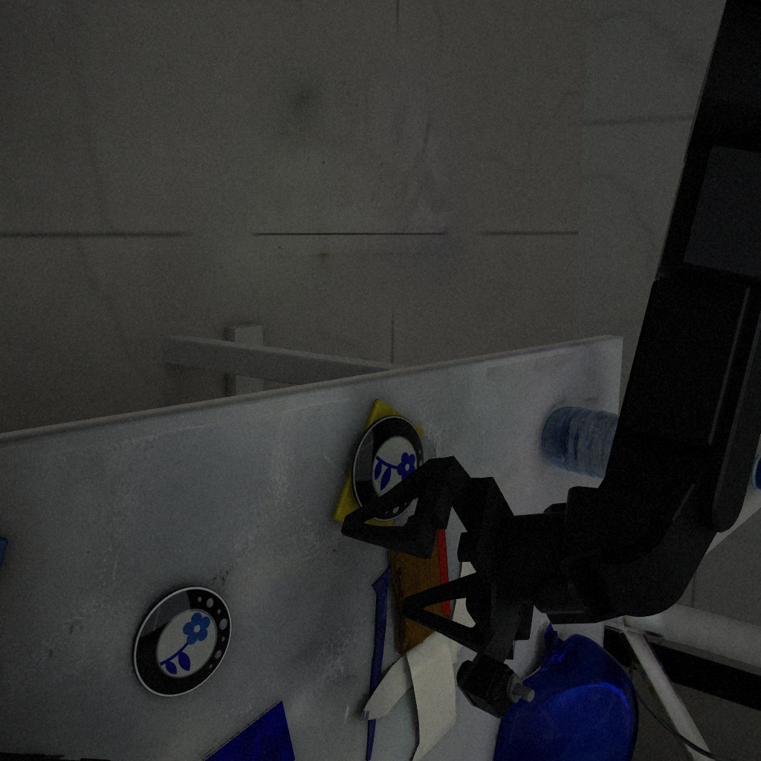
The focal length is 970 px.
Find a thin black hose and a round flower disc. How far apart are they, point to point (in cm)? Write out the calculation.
Thin black hose: at (681, 737), depth ~ 105.0 cm
Round flower disc: at (189, 654), depth ~ 63.1 cm
Difference across the image ~ 49.7 cm
Depth difference = 105.0 - 63.1 = 41.9 cm
Straight-line distance = sqrt(difference across the image**2 + depth difference**2) = sqrt(49.7**2 + 41.9**2) = 65.0 cm
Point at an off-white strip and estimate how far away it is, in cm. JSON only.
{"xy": [431, 658], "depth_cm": 84.8}
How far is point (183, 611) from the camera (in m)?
0.62
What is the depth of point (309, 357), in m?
1.28
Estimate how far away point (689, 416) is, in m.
0.60
